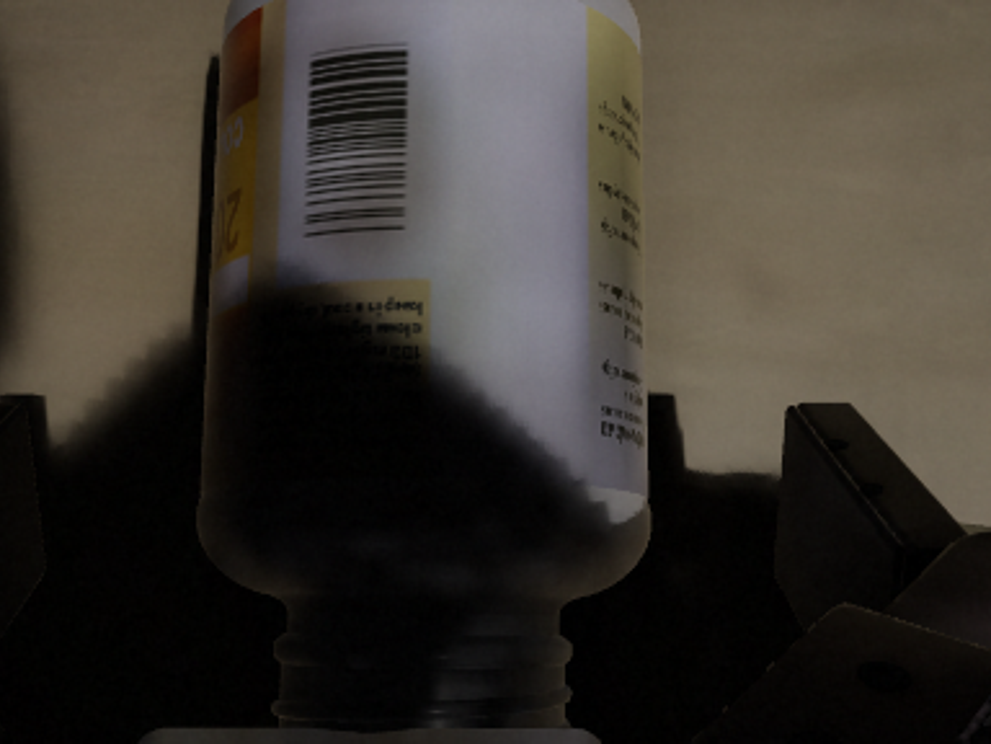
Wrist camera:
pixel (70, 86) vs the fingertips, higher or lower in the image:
higher
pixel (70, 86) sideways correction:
6 cm left
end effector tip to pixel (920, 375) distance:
8 cm
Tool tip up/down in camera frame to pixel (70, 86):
up
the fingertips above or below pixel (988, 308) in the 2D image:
below
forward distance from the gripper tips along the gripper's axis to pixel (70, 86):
6 cm
